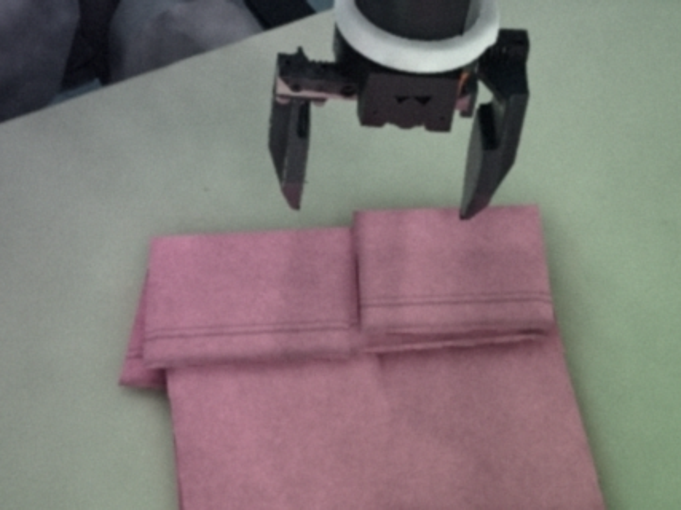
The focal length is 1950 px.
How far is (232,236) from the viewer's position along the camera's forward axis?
2.912 feet

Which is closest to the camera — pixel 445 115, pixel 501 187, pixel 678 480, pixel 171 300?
pixel 445 115

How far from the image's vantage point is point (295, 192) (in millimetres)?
810

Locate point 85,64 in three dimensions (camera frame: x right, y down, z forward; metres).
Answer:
(-0.149, -0.112, 1.145)

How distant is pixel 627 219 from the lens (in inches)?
35.64

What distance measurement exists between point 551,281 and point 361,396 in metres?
0.112

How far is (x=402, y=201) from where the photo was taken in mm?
919

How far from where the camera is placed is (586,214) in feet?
2.980

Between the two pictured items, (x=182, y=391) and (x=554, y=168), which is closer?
(x=182, y=391)

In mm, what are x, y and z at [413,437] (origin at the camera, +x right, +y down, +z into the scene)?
(31, 77, 819)

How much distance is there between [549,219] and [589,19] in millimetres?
137

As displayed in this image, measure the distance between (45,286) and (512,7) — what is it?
28.5 centimetres

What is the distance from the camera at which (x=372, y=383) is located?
32.88 inches

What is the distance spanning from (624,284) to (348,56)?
0.657 feet

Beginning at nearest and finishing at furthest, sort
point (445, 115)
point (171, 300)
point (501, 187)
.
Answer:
point (445, 115)
point (171, 300)
point (501, 187)

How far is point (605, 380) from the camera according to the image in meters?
0.846

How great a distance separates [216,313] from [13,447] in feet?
0.343

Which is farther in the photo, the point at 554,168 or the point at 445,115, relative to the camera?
the point at 554,168

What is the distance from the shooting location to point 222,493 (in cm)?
80.6

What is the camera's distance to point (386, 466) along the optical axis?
810 millimetres

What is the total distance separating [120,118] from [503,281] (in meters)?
0.222

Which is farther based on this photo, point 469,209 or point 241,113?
point 241,113

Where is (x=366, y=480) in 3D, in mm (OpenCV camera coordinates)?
(11, 93, 806)
